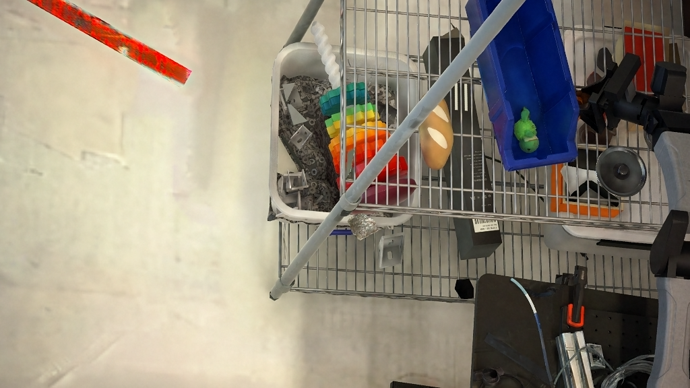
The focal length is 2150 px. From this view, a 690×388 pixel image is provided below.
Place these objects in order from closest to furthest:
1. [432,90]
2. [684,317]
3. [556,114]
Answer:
[432,90]
[684,317]
[556,114]

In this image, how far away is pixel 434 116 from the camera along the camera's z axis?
3.86m

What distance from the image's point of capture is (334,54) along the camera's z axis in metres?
4.41

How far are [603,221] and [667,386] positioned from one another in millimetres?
405

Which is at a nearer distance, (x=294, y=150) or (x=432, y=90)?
(x=432, y=90)

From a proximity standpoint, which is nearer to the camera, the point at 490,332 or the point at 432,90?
the point at 432,90

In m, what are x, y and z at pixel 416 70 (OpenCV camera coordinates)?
(0.146, -0.255, 4.425)

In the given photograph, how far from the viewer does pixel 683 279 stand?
3645 millimetres

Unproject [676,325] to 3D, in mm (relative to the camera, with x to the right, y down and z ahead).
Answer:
(562, 222, 3640)

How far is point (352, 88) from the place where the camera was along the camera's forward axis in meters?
4.28

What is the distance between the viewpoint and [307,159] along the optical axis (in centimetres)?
440.4

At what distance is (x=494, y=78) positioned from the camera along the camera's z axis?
152.26 inches

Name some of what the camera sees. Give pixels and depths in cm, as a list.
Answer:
- silver lid (629,177): 395.8 cm
- bracket (395,246): 444.2 cm
- green plush toy (524,133): 389.6 cm

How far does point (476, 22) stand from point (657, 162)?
0.72 meters

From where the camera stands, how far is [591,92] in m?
3.97

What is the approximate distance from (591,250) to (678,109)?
737 millimetres

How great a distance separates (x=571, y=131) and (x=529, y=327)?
1.188 ft

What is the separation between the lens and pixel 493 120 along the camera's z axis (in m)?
3.91
